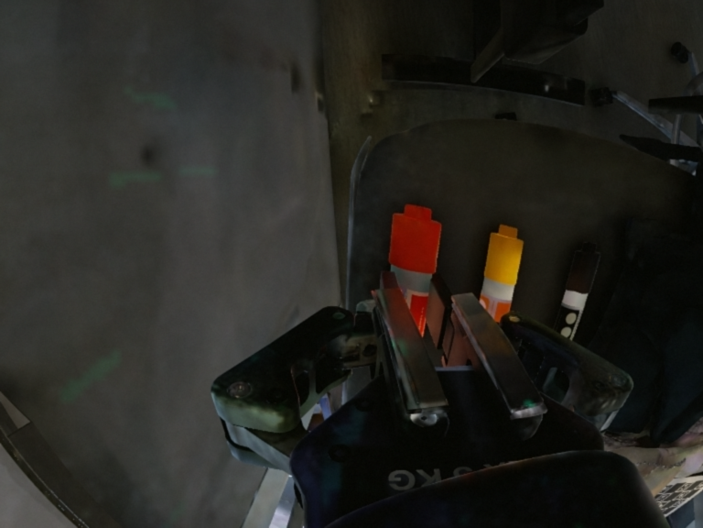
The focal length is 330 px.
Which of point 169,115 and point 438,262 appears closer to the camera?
point 438,262

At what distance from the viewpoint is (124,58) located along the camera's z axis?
19.1 cm

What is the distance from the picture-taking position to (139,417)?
0.224m

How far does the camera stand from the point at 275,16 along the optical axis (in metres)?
0.470

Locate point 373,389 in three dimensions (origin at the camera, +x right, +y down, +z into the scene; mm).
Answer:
(6, 34, 85)

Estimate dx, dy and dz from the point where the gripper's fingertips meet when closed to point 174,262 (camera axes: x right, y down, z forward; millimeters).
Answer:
(-202, -15, 122)

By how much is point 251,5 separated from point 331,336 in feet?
1.720

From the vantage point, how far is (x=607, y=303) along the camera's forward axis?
0.556 feet

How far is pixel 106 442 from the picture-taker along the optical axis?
0.182 m

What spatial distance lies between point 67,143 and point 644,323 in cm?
40.8

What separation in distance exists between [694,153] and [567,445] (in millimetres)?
294

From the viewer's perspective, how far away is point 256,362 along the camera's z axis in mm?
89

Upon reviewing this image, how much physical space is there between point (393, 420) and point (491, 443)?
25mm

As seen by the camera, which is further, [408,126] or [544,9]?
[408,126]

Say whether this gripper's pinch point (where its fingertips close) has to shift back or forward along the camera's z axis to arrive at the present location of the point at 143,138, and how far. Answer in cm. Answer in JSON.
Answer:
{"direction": "forward", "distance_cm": 6.7}

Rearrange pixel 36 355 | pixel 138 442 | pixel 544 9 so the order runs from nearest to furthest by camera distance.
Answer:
pixel 544 9, pixel 36 355, pixel 138 442

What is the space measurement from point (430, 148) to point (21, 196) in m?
0.246

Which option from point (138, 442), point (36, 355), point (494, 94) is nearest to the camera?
point (36, 355)

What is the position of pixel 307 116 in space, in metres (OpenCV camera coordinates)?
(-0.099, -0.329, 0.685)

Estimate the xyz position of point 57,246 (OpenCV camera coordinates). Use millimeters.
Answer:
(-196, -12, 158)

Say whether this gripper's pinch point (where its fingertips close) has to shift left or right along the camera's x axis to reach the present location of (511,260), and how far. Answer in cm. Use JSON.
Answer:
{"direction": "right", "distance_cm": 5.1}

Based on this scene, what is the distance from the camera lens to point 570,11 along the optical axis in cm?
7.3

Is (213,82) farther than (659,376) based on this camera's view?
Yes

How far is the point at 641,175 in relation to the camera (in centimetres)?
15.0

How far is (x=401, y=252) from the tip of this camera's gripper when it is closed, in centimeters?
2.4

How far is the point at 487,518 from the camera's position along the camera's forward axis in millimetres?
29

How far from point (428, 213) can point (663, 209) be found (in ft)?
0.560
